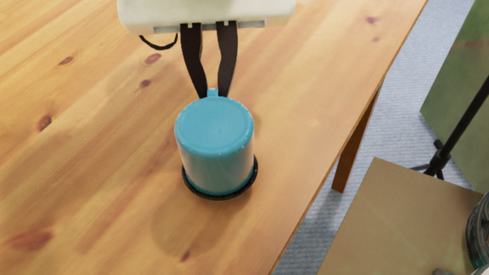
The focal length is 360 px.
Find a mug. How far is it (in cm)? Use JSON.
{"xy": [203, 123], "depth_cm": 36.4}
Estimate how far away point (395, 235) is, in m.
0.570
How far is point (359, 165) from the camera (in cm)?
136.1
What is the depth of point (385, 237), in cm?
56.9
